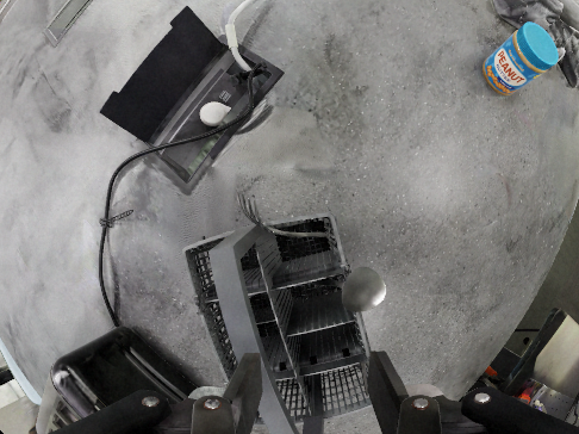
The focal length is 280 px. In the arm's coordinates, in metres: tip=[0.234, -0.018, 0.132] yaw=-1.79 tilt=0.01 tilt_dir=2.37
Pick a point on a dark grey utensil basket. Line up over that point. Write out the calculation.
Dark grey utensil basket: pixel (300, 348)
Spot straight below the gripper: (315, 273)
Error right in the picture: about -0.017 m
Error up in the picture: about -0.090 m
Picture right, in the arm's axes = (cos(yaw), sin(yaw)) = (cos(-1.79), sin(-1.79)) = (-0.217, -0.976)
Picture up, in the arm's axes = (-sin(yaw), cos(yaw)) = (0.976, -0.217)
Move = error right * picture right + error up * picture up = -0.017 * (-0.217, -0.976) + (-0.090) * (0.976, -0.217) = (-0.084, 0.036) m
New position = tip + move = (0.234, -0.018) + (-0.084, 0.036) = (0.150, 0.018) m
Length of the move = sqrt((-0.084)^2 + 0.036^2) = 0.091 m
Lined up before moving (within 0.02 m)? 0.091 >= 0.02, so no
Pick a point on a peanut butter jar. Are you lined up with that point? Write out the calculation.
Peanut butter jar: pixel (509, 73)
Spot straight below the gripper: (315, 273)
Error right in the picture: about 0.292 m
Error up in the picture: about 0.269 m
Picture right, in the arm's axes = (cos(yaw), sin(yaw)) = (cos(-1.79), sin(-1.79)) = (-0.217, -0.976)
Picture up, in the arm's axes = (-sin(yaw), cos(yaw)) = (0.976, -0.217)
Move = error right * picture right + error up * picture up = 0.292 * (-0.217, -0.976) + 0.269 * (0.976, -0.217) = (0.199, -0.343) m
New position = tip + move = (0.234, -0.018) + (0.199, -0.343) = (0.433, -0.361) m
Length of the move = sqrt(0.199^2 + (-0.343)^2) = 0.397 m
Lined up (within 0.02 m)? 0.397 >= 0.02, so no
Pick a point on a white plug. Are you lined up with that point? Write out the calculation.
White plug: pixel (217, 110)
Spot straight below the gripper: (315, 273)
Error right in the picture: about -0.145 m
Error up in the picture: about 0.220 m
Picture right, in the arm's axes = (cos(yaw), sin(yaw)) = (cos(-1.79), sin(-1.79)) = (-0.217, -0.976)
Picture up, in the arm's axes = (-sin(yaw), cos(yaw)) = (0.976, -0.217)
Move = error right * picture right + error up * picture up = -0.145 * (-0.217, -0.976) + 0.220 * (0.976, -0.217) = (0.246, 0.094) m
New position = tip + move = (0.234, -0.018) + (0.246, 0.094) = (0.480, 0.076) m
Length of the move = sqrt(0.246^2 + 0.094^2) = 0.263 m
Lined up (within 0.02 m)? 0.263 >= 0.02, so no
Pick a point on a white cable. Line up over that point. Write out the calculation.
White cable: pixel (235, 51)
Spot straight below the gripper: (315, 273)
Error right in the picture: about -0.121 m
Error up in the picture: about 0.308 m
Picture right, in the arm's axes = (cos(yaw), sin(yaw)) = (cos(-1.79), sin(-1.79)) = (-0.217, -0.976)
Picture up, in the arm's axes = (-sin(yaw), cos(yaw)) = (0.976, -0.217)
Move = error right * picture right + error up * picture up = -0.121 * (-0.217, -0.976) + 0.308 * (0.976, -0.217) = (0.327, 0.051) m
New position = tip + move = (0.234, -0.018) + (0.327, 0.051) = (0.561, 0.033) m
Length of the move = sqrt(0.327^2 + 0.051^2) = 0.331 m
Lined up before moving (within 0.02 m)? 0.331 >= 0.02, so no
